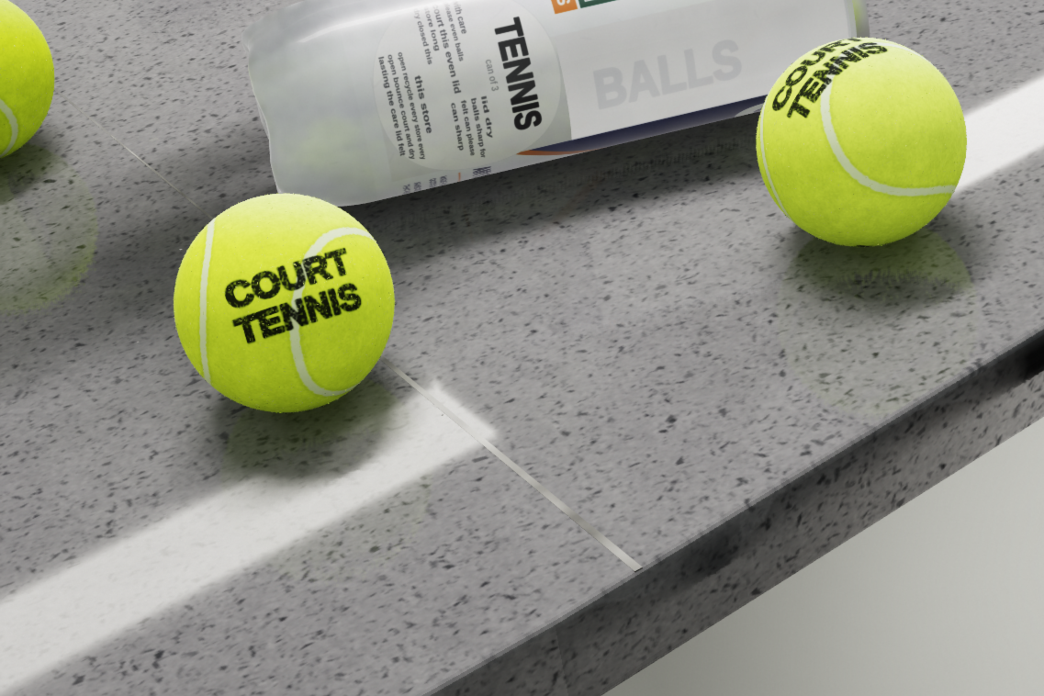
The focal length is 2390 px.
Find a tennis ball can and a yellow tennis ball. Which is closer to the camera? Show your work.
Tennis ball can: at (440, 75), depth ≈ 80.5 cm
Yellow tennis ball: at (275, 275), depth ≈ 70.2 cm
Comparison: 70.2 < 80.5
Closer to the camera: yellow tennis ball
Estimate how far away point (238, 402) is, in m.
0.73
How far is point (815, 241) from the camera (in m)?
0.79
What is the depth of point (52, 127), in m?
0.94
